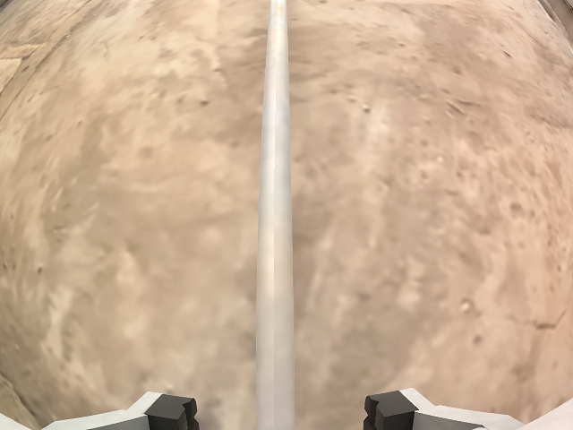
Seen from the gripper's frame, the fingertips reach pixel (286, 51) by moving 3 mm to the right, 151 mm up and 33 mm forward.
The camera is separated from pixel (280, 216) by 93 mm.
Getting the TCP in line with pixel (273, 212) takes 2 mm to the left and 64 mm up.
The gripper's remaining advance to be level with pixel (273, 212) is 8 mm.
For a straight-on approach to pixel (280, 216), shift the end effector 0 mm to the right and 63 mm up.
